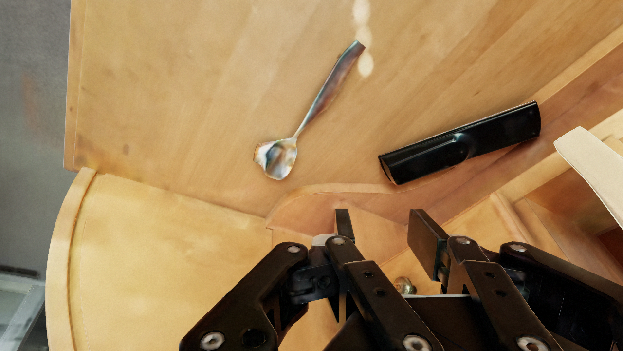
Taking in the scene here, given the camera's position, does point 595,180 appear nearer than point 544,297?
No

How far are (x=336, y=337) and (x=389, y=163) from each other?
1.121 feet

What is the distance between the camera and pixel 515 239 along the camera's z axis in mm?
211

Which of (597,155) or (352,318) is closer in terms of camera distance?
(352,318)

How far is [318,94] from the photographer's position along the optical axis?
32.9cm

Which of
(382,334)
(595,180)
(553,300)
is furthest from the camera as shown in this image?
(595,180)

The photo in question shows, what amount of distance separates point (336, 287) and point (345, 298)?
0.024 metres

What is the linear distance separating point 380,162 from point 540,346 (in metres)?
0.360

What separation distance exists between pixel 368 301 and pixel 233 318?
3.6 cm

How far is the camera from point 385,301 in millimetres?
78

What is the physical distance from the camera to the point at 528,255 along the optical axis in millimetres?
109

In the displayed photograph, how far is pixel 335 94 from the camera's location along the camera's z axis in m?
0.335

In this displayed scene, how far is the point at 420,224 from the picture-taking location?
0.146 metres

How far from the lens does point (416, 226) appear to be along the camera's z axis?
0.151 m

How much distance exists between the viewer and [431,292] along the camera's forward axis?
0.253m

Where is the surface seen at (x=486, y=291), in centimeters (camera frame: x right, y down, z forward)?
(4.9, 3.2, 8.3)

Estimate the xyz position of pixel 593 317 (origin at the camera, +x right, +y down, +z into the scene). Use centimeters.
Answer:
(9.1, 4.6, 9.5)
